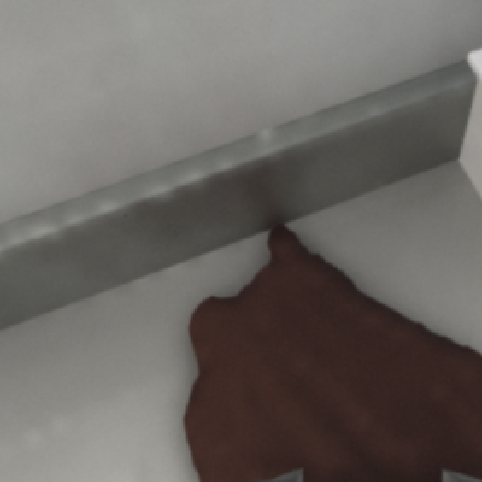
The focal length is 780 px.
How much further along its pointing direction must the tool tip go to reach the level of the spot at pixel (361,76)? 1.3 inches
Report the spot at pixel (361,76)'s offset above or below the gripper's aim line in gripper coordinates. up: 4.8 inches
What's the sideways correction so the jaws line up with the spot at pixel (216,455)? left: 1.9 inches
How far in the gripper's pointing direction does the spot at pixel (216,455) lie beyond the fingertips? 0.8 inches
